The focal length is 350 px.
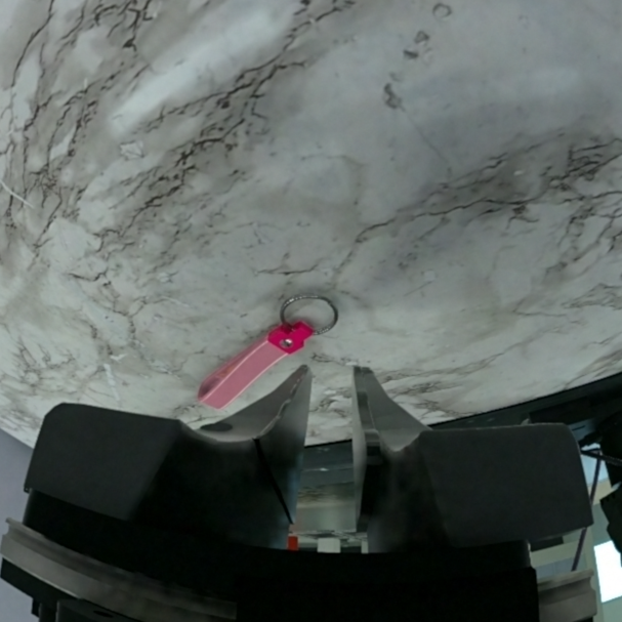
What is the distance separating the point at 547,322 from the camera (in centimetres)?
17.6

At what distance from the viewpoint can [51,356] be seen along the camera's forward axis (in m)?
0.235

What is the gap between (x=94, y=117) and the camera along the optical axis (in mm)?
108

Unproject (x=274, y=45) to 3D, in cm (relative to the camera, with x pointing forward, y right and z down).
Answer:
(9.2, -1.4, -8.6)

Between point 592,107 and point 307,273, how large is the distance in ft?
0.473

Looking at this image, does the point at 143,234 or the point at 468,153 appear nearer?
the point at 468,153

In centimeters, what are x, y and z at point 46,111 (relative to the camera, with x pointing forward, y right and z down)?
(10.3, -11.1, -8.4)

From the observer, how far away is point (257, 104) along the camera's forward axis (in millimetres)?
108

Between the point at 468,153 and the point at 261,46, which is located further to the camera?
the point at 468,153

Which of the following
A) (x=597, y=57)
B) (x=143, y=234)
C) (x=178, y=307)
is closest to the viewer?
(x=597, y=57)

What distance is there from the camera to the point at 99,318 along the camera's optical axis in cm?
19.7

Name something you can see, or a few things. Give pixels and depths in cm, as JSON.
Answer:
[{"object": "pink keyring", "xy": [286, 334], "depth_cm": 18.5}]

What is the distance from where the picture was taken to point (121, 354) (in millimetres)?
224

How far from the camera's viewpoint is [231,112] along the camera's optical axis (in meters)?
0.110

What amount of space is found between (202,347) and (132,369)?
7.2 cm

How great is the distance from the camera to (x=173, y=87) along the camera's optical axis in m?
0.102

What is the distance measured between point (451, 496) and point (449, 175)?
0.402 ft

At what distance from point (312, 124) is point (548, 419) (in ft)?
0.936
